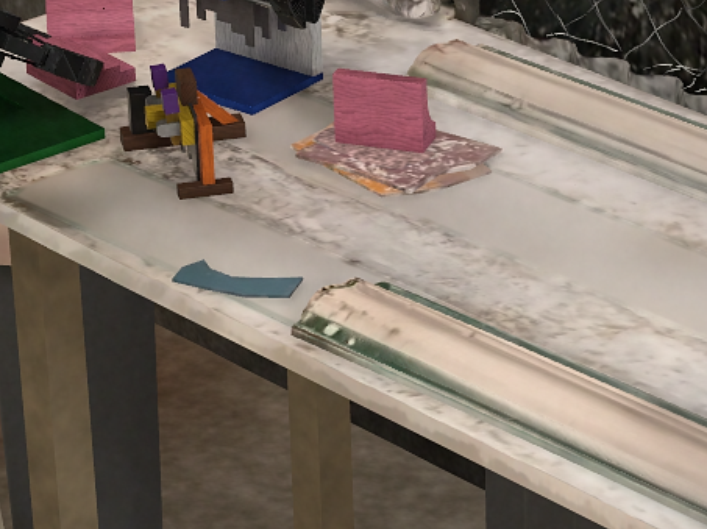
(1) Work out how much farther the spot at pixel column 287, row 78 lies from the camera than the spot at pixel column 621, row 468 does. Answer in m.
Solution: Just about 0.71m.
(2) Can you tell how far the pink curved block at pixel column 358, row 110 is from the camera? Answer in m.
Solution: It's 3.14m away.
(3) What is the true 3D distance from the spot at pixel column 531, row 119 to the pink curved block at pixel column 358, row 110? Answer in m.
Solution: I get 0.18m.
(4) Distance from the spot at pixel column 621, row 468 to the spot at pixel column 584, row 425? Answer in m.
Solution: Somewhere around 0.06m.
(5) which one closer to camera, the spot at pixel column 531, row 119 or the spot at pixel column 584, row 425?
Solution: Pretty sure it's the spot at pixel column 584, row 425.
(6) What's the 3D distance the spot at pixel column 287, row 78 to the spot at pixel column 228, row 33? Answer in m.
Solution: 0.10m
